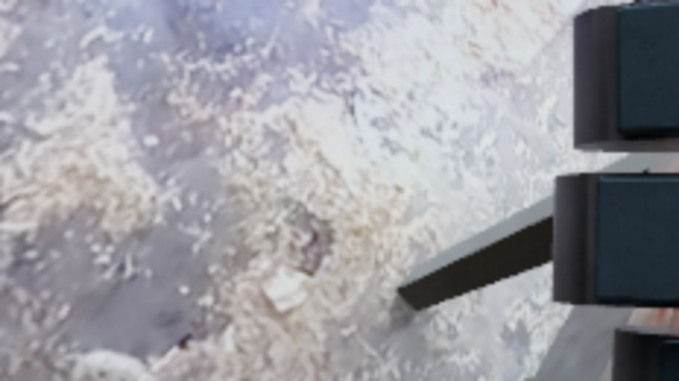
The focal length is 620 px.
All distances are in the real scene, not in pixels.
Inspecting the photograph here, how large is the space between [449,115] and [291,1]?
31.9cm

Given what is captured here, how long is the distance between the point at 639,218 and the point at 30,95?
3.044 ft

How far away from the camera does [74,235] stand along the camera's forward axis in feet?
2.84

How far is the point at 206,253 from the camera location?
0.91m

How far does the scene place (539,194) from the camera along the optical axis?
1116mm

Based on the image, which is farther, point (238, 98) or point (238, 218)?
point (238, 98)

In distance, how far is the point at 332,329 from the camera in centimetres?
91.9

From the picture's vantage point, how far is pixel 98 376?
81.8 centimetres

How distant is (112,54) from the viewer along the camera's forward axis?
3.156 ft

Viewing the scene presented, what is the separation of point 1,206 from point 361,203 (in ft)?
1.51

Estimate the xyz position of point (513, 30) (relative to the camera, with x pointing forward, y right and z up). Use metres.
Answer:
(1.223, 0.353, 0.319)

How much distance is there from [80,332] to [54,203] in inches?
6.58

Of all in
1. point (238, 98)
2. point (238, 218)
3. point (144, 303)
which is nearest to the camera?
point (144, 303)

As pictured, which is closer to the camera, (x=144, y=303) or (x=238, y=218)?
(x=144, y=303)

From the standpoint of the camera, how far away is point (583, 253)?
0.346ft

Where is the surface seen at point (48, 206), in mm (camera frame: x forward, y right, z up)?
(871, -352, -26)

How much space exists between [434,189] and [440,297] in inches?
9.25

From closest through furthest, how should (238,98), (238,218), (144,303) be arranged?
(144,303), (238,218), (238,98)

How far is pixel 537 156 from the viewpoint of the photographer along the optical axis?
1.14 m

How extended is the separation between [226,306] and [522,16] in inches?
32.15

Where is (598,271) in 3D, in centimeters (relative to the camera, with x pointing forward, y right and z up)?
(10.2, 4.6, -1.4)

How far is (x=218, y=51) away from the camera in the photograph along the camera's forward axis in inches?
39.84
